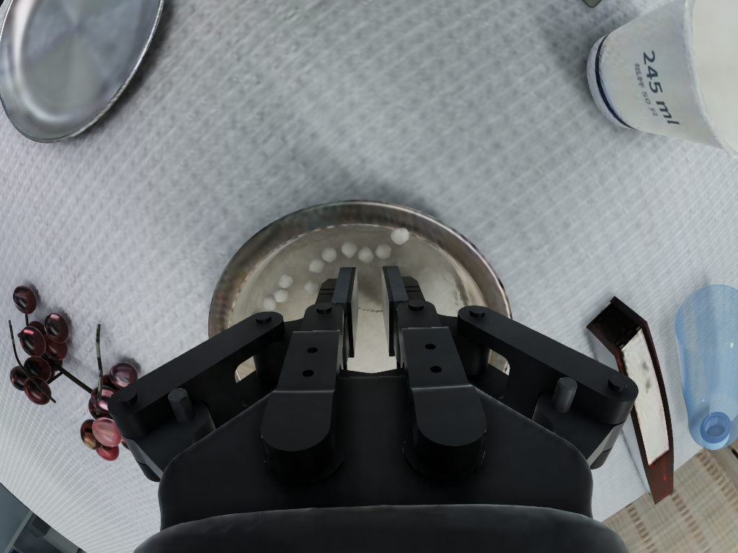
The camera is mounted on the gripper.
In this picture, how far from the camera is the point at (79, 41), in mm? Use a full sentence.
The camera is separated from the point at (79, 41) by 128 mm.
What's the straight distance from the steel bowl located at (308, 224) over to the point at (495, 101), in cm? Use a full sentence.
The estimated distance from the point at (495, 101) to the steel bowl located at (308, 224) is 10.3 cm.
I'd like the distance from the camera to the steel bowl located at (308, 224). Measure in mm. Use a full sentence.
From the viewpoint of this photo, the steel bowl located at (308, 224) is 133 mm away.
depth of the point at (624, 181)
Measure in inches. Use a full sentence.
The point at (624, 181) has a depth from the camera of 6.4 in.
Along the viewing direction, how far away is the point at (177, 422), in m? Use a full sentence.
The estimated depth of the point at (177, 422) from the camera is 0.075 m.
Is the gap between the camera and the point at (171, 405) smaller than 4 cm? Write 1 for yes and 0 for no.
0
